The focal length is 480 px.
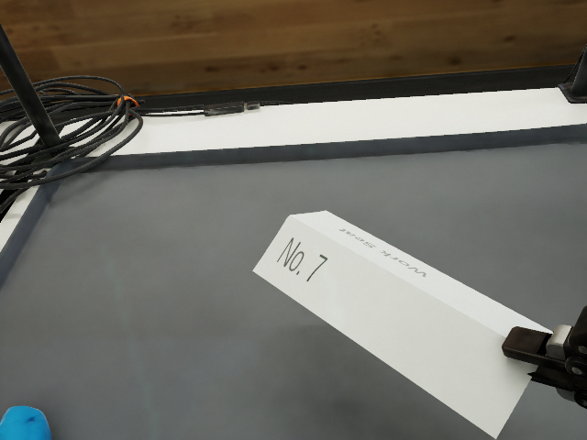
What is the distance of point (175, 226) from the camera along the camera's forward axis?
587 mm

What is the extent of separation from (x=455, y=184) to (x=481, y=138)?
90 mm

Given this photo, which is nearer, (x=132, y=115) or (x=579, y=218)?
(x=579, y=218)

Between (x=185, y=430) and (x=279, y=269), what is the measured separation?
162 millimetres

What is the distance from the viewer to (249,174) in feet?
2.12

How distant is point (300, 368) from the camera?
0.44m

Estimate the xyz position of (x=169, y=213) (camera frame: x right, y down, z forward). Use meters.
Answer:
(-0.158, -0.009, 0.606)

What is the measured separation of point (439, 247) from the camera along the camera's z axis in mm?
524

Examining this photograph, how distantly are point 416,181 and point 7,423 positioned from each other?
0.49 metres

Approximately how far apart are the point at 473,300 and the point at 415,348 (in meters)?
0.06

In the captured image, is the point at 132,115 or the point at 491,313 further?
the point at 132,115

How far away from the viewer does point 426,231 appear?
1.777ft

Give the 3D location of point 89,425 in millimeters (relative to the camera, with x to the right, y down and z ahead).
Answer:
(-179, 180, 417)

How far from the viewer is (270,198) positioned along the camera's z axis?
1.994 ft

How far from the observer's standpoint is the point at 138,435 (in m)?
0.41

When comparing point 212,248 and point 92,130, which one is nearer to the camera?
point 212,248

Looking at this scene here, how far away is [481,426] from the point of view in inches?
11.51
